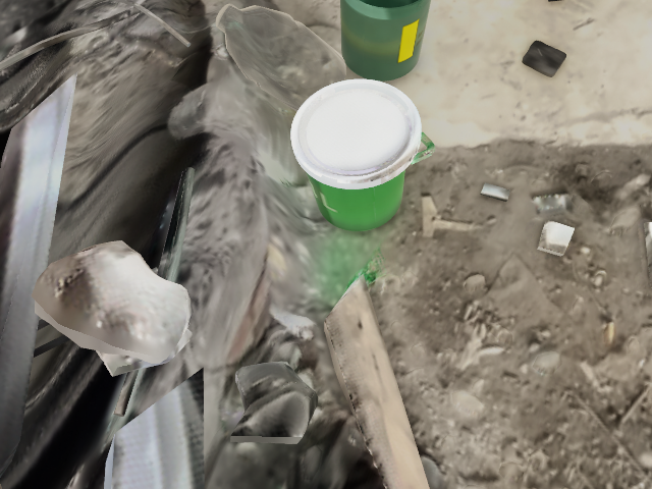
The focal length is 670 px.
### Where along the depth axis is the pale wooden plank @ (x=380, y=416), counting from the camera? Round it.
roughly 1.02 m

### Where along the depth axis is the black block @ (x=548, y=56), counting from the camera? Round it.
roughly 1.35 m

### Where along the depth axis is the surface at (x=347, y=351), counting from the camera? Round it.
roughly 1.08 m

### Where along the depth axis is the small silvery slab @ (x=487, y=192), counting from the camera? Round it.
roughly 1.26 m

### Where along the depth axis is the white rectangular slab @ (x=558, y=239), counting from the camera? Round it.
roughly 1.20 m

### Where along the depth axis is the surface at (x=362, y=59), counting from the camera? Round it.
roughly 1.32 m

